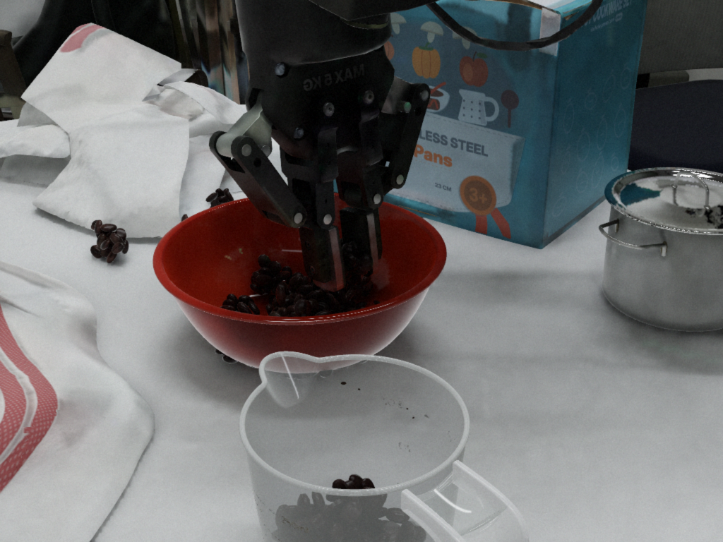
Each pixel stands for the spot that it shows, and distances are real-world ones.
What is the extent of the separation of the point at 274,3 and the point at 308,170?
0.086 metres

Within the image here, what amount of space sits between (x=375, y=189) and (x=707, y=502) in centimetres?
22.4

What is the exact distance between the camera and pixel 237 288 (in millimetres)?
578

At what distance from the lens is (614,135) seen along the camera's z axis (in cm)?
71.0

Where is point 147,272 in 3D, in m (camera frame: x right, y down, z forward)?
(-0.142, 0.001, 0.626)

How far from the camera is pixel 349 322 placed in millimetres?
466

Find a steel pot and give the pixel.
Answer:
(651, 295)

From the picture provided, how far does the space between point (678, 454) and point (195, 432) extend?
23.7 cm

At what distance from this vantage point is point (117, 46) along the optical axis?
85.7 cm

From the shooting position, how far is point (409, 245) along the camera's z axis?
0.565 m

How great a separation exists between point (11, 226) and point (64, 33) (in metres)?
1.500

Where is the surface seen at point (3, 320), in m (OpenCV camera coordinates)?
(-0.205, 0.028, 0.539)

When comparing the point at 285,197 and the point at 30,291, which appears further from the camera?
the point at 30,291

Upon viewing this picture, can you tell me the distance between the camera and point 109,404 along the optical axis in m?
0.470

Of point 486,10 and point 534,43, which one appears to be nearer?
point 534,43

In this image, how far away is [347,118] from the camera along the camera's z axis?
0.482 m

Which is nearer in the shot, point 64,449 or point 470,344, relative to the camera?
point 64,449

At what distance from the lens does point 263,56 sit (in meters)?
0.446
